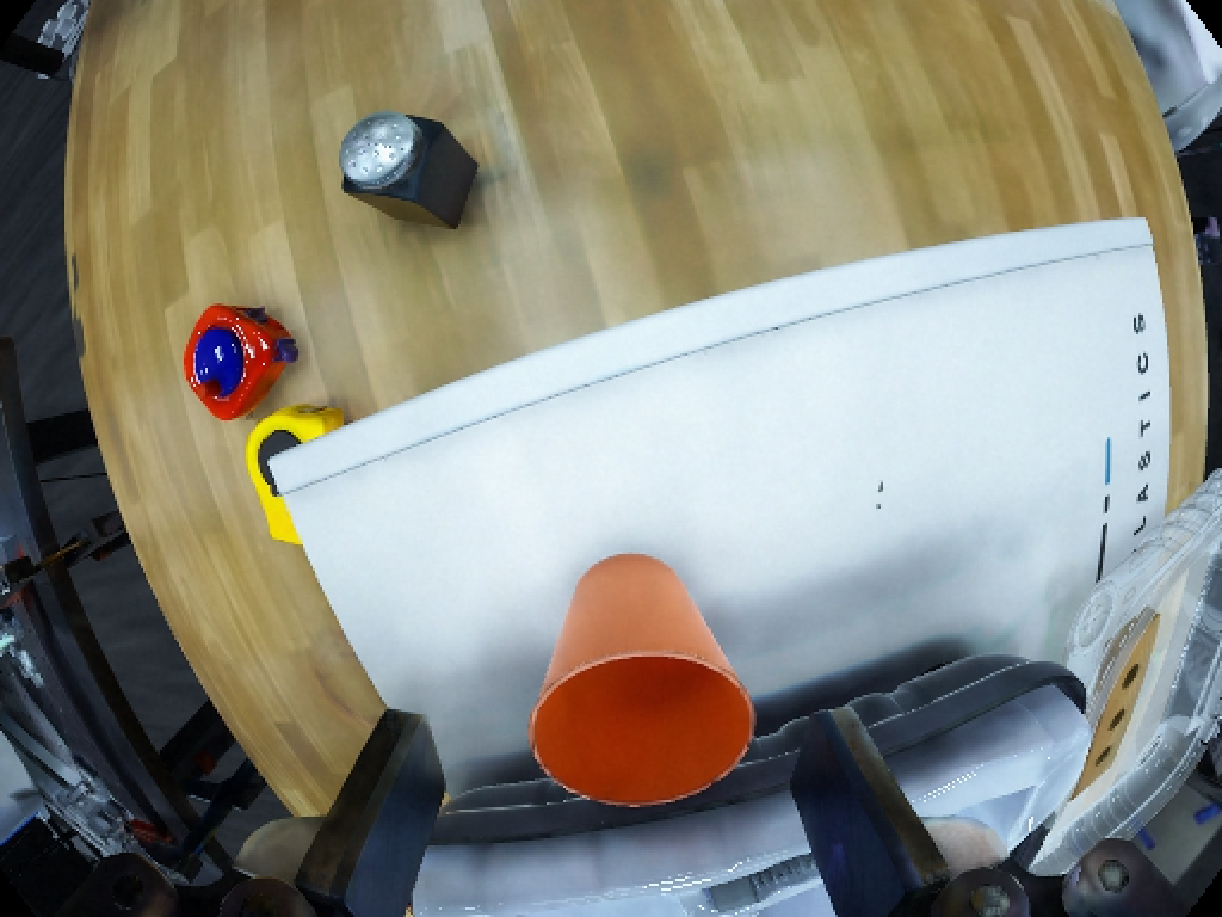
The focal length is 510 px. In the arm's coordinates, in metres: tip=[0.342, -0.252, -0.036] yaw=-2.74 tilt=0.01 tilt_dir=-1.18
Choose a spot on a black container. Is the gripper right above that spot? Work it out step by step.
Black container: at (404, 175)
Spot straight below the gripper: (617, 603)
Gap right in the image ≈ -0.076 m
Gap up in the image ≈ 0.131 m
Image right, in the arm's axes = (cos(yaw), sin(yaw)) = (cos(-2.74), sin(-2.74)) = (-0.920, -0.391)
Image up, in the arm's axes = (-sin(yaw), cos(yaw)) = (0.391, -0.920)
Move = gap right × image right + gap up × image up = -0.076 × (-0.920, -0.391) + 0.131 × (0.391, -0.920) = (0.121, -0.091) m
Target = tip + move = (0.342, -0.252) + (0.121, -0.091) = (0.463, -0.343) m
Length of the move = √(0.121² + (-0.091)²) = 0.151 m
Lined up (within 0.02 m)? 0.151 ≥ 0.02, so no
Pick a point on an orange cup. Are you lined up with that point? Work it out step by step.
Orange cup: at (671, 715)
Spot straight below the gripper: (617, 603)
Gap right in the image ≈ 0.012 m
Gap up in the image ≈ -0.015 m
Image right, in the arm's axes = (cos(yaw), sin(yaw)) = (cos(-2.74), sin(-2.74)) = (-0.920, -0.391)
Image up, in the arm's axes = (-sin(yaw), cos(yaw)) = (0.391, -0.920)
Move = gap right × image right + gap up × image up = 0.012 × (-0.920, -0.391) + (-0.015) × (0.391, -0.920) = (-0.017, 0.009) m
Target = tip + move = (0.342, -0.252) + (-0.017, 0.009) = (0.325, -0.243) m
Length of the move = √((-0.017)² + 0.009²) = 0.019 m
Lined up (within 0.02 m)? 0.019 < 0.02, so yes
